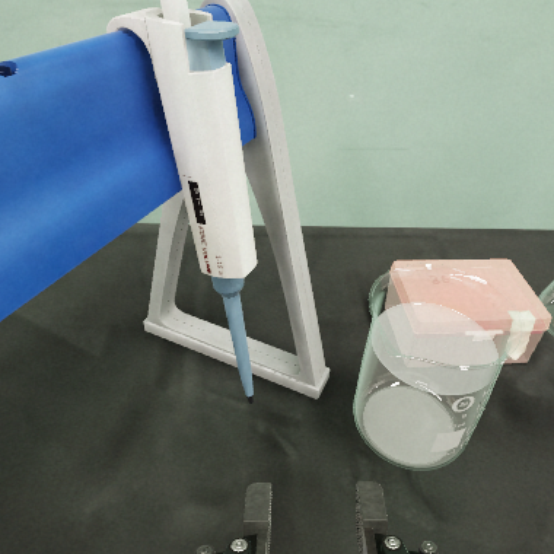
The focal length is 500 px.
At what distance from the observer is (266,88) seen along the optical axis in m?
0.27

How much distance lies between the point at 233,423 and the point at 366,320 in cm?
16.1

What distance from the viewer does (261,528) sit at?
154mm

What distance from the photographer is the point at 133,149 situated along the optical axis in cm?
20.5

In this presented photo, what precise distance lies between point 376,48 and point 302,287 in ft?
1.71

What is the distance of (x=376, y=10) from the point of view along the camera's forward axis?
2.242 ft

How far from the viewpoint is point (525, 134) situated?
815mm

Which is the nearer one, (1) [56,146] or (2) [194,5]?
(1) [56,146]

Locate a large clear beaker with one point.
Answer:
(419, 347)

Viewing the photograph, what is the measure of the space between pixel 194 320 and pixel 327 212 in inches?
20.19

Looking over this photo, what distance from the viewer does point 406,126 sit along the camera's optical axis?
0.80 m

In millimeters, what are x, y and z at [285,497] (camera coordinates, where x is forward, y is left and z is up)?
(329, -5, -143)

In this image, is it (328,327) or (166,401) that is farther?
(328,327)

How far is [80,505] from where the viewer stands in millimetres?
322

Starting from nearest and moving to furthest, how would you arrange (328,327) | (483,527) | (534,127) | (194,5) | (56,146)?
(56,146) → (483,527) → (328,327) → (194,5) → (534,127)

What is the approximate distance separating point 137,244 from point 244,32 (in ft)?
1.08

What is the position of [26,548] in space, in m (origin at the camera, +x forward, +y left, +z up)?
(0.302, 0.145, -0.158)

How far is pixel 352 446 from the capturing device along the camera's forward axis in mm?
359
